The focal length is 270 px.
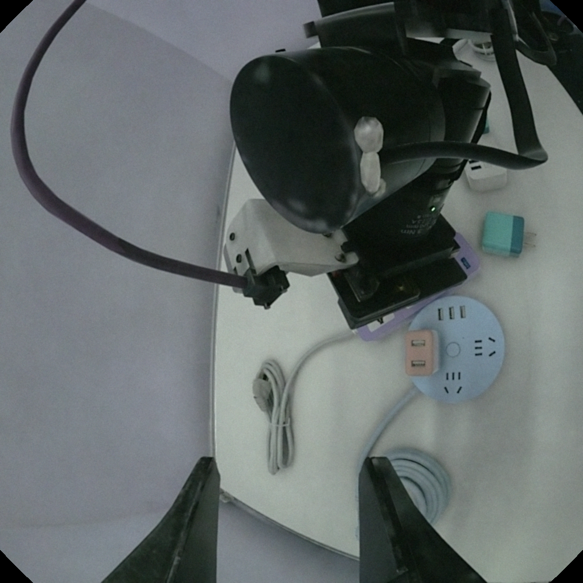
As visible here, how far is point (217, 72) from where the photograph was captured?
25.20 inches

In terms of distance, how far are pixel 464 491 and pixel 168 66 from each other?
3.463 ft

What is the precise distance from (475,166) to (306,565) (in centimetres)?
64.0

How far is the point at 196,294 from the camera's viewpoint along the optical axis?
0.569 m

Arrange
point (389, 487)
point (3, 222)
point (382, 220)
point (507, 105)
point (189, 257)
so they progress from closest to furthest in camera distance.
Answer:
point (389, 487)
point (382, 220)
point (507, 105)
point (3, 222)
point (189, 257)

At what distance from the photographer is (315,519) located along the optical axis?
314 millimetres

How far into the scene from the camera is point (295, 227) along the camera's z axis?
153 millimetres

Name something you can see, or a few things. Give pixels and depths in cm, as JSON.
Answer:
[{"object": "pink plug", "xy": [422, 340], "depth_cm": 21.8}, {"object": "blue round power strip", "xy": [466, 325], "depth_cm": 22.4}]

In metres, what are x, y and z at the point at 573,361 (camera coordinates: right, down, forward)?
(0.287, 0.071, 0.158)

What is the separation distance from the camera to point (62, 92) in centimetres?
29.8

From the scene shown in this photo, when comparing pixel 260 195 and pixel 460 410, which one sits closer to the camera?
pixel 460 410

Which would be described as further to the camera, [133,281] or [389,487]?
[133,281]

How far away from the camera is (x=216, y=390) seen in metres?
0.514

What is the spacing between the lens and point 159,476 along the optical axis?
42.3 centimetres

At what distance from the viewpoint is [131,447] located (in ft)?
1.299

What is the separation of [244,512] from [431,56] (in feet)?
2.396

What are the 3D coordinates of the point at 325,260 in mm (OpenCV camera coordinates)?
(19, -17, 145)

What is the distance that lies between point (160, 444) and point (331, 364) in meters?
0.400
